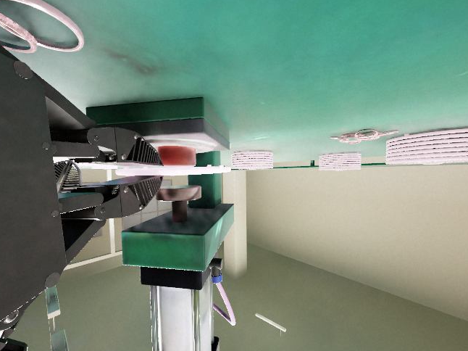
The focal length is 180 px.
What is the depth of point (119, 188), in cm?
11.7
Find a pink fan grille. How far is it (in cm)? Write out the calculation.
Position in the image: (130, 172)
Edge pixels: (115, 172), (231, 169)
Span in the image = sqrt((231 - 115)^2 + (172 - 169)^2) = 116 px
Real span: about 12.4 cm
Depth = focal length * real span / span in the image = 180 * 12.4 / 116 = 19.2 cm
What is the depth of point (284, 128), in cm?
28.4
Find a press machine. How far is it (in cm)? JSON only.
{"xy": [185, 249], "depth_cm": 19.2}
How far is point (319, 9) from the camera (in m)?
0.077
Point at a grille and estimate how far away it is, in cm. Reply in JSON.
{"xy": [450, 159], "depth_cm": 29.3}
